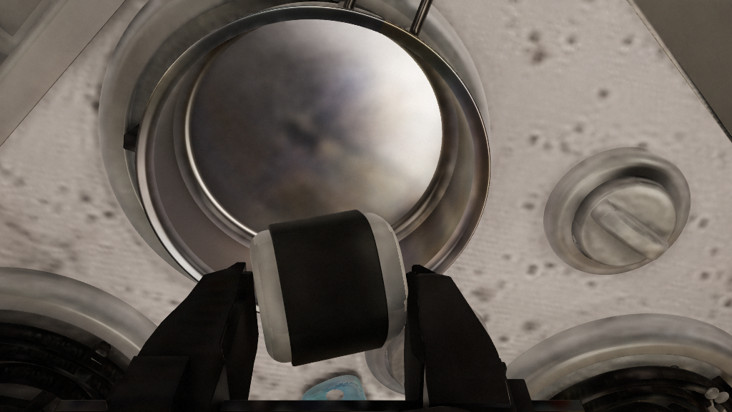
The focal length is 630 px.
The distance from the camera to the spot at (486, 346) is 5 in.
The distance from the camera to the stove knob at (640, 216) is 9 in.
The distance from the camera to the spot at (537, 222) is 9 in.
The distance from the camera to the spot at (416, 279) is 6 in.
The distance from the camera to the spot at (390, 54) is 7 in.
